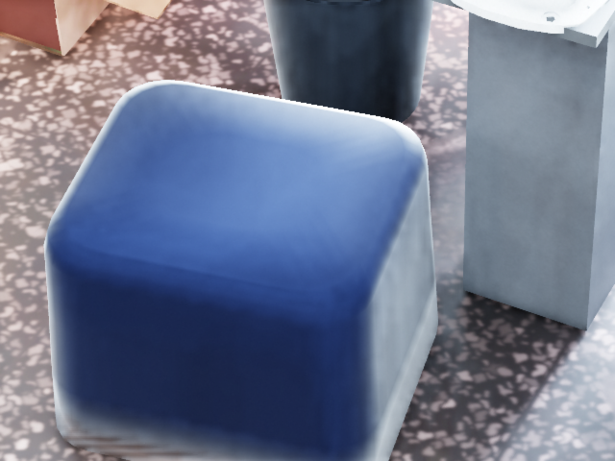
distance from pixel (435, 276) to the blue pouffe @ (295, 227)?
roughly 35 cm

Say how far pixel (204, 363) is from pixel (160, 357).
It's about 4 cm.

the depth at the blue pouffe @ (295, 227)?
Estimated at 218 cm.

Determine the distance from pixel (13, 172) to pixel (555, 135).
Approximately 67 cm.

